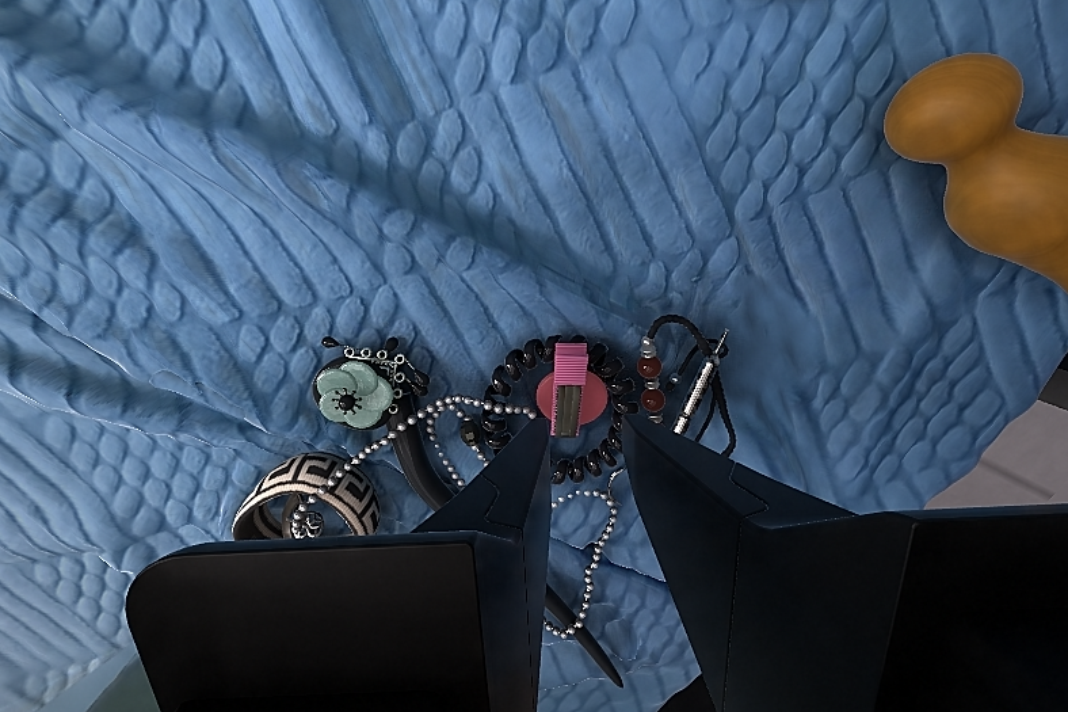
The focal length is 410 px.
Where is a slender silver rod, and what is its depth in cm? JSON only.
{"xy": [702, 381], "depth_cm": 13.1}
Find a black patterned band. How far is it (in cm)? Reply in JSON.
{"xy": [302, 472], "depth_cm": 13.9}
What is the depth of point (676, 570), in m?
0.07
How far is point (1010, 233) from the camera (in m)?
0.11
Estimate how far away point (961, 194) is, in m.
0.11
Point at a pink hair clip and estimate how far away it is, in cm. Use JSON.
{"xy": [568, 402], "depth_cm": 13.5}
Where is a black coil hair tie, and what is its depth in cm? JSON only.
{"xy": [579, 465], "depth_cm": 14.1}
